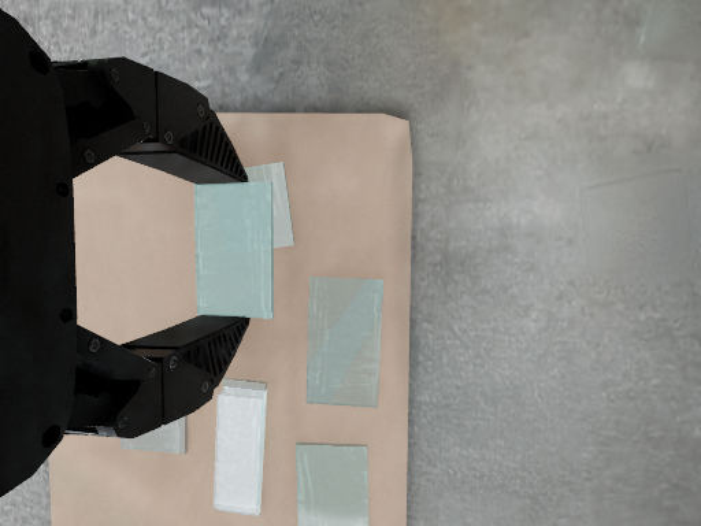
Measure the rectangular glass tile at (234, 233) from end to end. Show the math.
Real span ≈ 7.1 cm
Edges: (234, 183), (234, 316)
Span in pixels = 316 - 183 = 133 px
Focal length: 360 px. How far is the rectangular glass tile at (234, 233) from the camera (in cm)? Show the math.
Distance from the camera = focal length * real span / span in pixels = 360 * 7.1 / 133 = 19.2 cm
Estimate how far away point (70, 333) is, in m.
0.071
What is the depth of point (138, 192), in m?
0.226
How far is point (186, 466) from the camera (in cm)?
23.2
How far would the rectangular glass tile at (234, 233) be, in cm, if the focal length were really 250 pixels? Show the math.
Distance from the camera = focal length * real span / span in pixels = 250 * 7.1 / 133 = 13.3 cm
